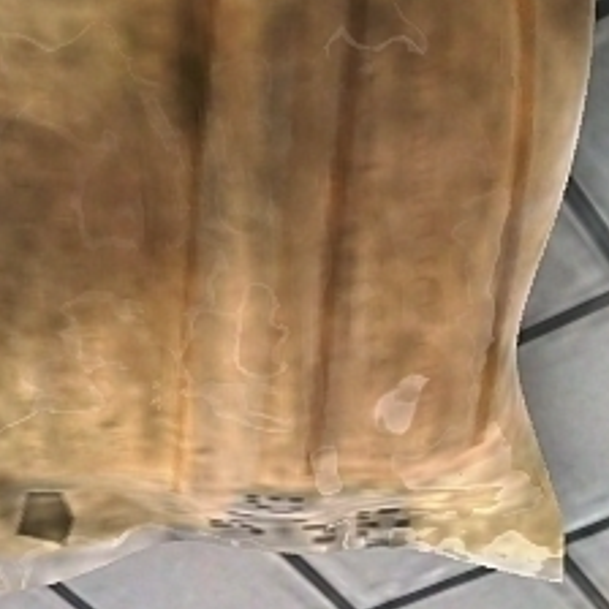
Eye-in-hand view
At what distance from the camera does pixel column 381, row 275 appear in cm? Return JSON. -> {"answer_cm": 17.6}
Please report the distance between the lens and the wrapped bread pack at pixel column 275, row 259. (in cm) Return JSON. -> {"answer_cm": 17.1}
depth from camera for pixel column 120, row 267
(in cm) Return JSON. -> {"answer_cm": 17.4}
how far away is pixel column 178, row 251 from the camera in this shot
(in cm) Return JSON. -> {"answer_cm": 17.1}
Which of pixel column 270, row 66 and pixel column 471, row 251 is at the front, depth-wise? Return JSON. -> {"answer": "pixel column 270, row 66"}
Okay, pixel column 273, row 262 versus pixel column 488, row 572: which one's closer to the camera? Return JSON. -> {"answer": "pixel column 273, row 262"}
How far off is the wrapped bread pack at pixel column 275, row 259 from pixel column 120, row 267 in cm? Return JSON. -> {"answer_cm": 1.8}
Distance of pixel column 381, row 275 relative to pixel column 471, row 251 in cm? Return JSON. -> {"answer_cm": 1.1}
